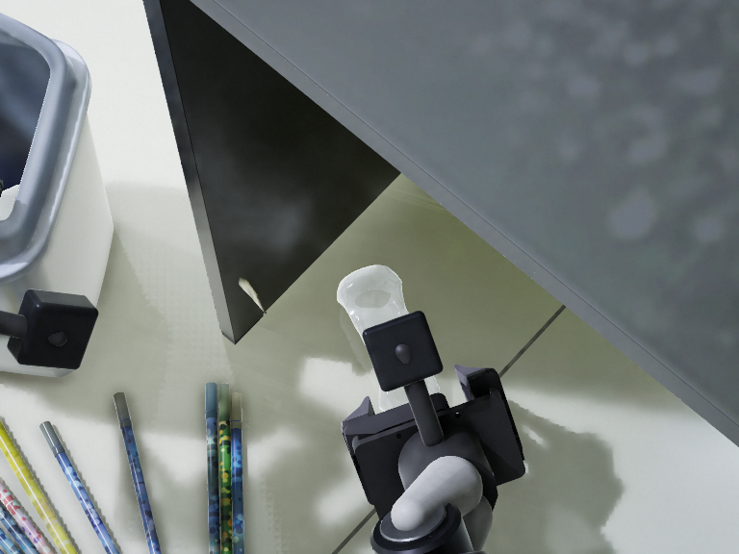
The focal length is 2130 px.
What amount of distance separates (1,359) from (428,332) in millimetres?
337

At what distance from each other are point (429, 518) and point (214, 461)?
25.0cm

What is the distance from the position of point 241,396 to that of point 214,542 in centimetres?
10.9

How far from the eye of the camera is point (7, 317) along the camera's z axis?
4.062ft

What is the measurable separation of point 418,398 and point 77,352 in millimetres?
223

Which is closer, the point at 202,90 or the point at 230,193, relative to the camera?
the point at 202,90

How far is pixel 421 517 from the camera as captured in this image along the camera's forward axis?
128.0cm

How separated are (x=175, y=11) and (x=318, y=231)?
1.350 ft

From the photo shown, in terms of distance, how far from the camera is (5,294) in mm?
1365

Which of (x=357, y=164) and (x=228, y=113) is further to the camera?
(x=357, y=164)

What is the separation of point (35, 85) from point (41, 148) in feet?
0.36

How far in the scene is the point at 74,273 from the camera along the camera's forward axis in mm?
1454

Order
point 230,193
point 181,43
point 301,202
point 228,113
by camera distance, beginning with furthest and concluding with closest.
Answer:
point 301,202
point 230,193
point 228,113
point 181,43

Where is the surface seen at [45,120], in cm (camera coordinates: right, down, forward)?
(-20.4, -9.8, 134.0)

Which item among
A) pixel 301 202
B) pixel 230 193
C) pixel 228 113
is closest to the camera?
pixel 228 113

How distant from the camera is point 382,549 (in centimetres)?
128.1

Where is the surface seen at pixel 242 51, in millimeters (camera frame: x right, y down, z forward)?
(-73, -130, 1224)

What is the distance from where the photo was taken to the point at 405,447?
1.38 m

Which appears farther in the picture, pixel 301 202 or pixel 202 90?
pixel 301 202

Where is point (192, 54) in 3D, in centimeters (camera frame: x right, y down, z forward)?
(-9.7, -12.3, 117.6)

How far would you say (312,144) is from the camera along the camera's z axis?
4.600ft

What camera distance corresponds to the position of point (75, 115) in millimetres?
1363

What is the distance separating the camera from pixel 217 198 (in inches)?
52.50
